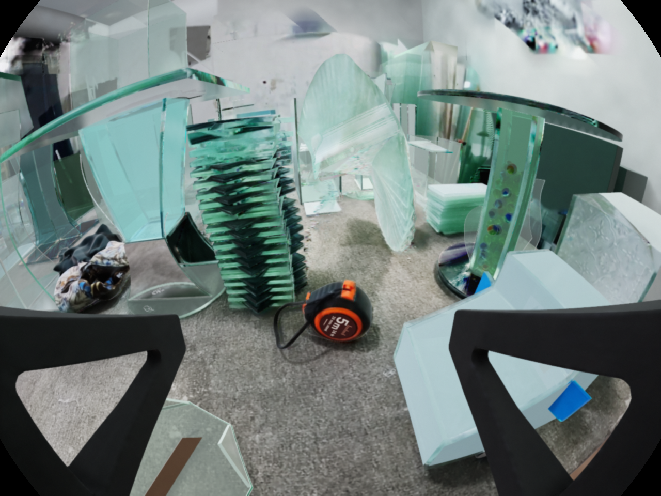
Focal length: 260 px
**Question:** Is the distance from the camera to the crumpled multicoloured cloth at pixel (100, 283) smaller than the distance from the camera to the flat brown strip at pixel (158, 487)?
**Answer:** no

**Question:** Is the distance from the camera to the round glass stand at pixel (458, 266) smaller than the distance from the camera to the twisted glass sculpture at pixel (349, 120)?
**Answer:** no

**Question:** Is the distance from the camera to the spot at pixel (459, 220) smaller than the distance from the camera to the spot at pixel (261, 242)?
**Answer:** no

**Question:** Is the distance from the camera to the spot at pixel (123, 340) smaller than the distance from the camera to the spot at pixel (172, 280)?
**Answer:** yes

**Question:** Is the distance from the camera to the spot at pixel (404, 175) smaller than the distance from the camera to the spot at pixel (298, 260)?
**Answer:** yes

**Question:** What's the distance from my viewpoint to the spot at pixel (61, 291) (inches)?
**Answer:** Approximately 11.7 inches.

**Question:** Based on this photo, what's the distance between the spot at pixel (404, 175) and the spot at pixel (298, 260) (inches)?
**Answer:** ~6.9 inches

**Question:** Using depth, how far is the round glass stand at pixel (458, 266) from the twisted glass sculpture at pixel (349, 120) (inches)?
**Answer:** I get 10.9 inches.

